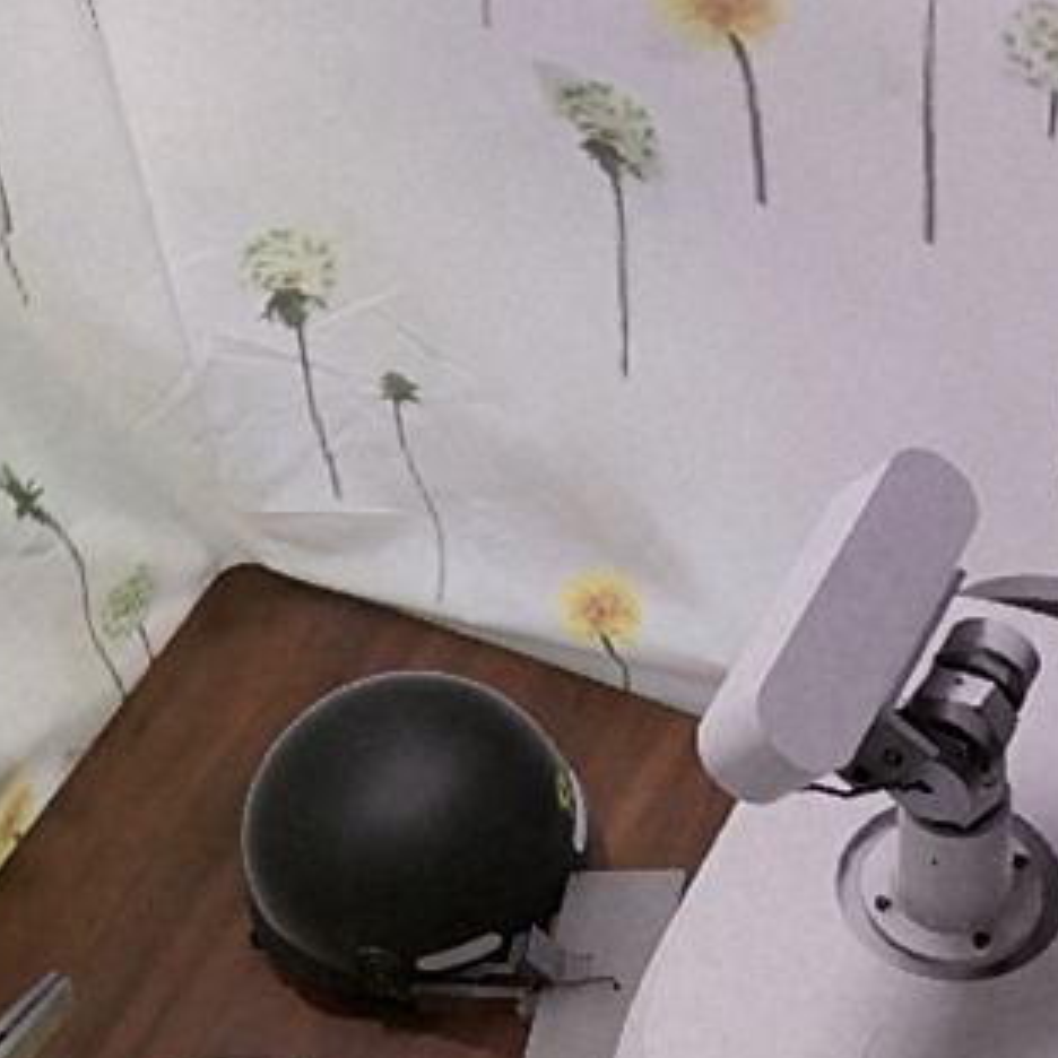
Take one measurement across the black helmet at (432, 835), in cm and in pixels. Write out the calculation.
Actual span ≈ 24.1 cm
Edges: (245, 835), (592, 835)
Span in pixels = 592 - 245 = 347 px
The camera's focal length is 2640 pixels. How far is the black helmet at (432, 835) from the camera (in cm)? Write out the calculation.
Depth = focal length × actual span / span in pixels = 2640 × 24.1 / 347 = 183.4 cm
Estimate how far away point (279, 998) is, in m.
1.879
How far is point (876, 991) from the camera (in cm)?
105.1
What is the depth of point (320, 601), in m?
2.123
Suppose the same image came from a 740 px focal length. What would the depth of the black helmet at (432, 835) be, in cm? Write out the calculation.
Depth = focal length × actual span / span in pixels = 740 × 24.1 / 347 = 51.4 cm
